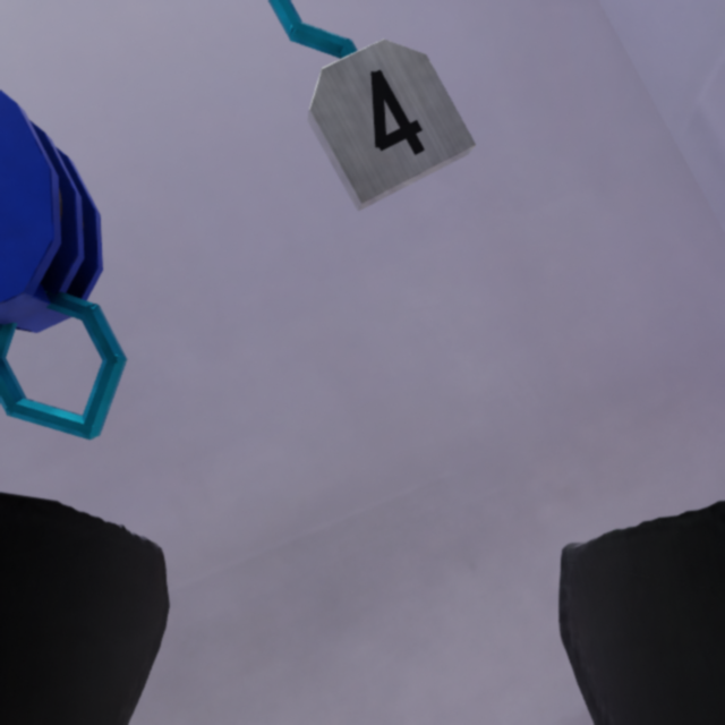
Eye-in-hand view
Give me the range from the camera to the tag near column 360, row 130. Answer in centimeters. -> It's 13.6 cm away.
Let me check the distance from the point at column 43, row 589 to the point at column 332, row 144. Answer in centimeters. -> Close to 11.6 cm.
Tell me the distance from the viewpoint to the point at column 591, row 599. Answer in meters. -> Approximately 0.061 m.
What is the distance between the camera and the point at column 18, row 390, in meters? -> About 0.122 m from the camera.
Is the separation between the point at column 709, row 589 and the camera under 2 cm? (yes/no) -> no
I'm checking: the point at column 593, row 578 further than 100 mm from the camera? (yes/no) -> no
